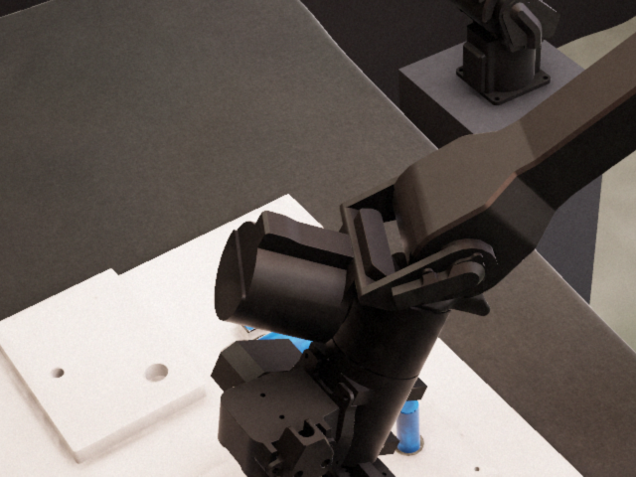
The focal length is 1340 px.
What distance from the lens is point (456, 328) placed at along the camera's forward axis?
101.6 cm

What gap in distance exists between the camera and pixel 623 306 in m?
2.049

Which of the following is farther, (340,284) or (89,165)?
(89,165)

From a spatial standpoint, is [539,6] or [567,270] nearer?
[539,6]

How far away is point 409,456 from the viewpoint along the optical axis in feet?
2.989

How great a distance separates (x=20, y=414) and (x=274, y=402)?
11.39 inches

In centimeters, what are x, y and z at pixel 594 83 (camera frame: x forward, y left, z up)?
(68.7, -14.2, 7.9)

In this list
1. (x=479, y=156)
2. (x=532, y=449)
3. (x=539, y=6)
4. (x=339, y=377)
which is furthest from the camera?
(x=539, y=6)

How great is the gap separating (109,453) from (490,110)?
485 mm

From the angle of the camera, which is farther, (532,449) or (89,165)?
(89,165)

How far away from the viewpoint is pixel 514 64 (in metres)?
1.202

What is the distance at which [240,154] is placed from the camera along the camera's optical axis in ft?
3.899

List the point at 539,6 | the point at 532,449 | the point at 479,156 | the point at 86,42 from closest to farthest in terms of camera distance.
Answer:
the point at 479,156 < the point at 532,449 < the point at 539,6 < the point at 86,42

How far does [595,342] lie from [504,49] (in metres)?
0.313

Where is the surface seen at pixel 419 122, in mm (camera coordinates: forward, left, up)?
(1275, -97, 110)

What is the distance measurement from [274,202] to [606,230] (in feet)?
3.824

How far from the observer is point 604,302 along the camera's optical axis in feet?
6.753

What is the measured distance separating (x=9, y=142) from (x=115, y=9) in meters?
0.224

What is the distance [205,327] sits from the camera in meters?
1.026

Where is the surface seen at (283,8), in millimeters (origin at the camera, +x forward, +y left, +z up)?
(1352, 35, 232)

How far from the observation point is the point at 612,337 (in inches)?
39.46

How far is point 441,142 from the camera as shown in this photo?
1252 mm

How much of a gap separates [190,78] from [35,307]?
33.3 centimetres
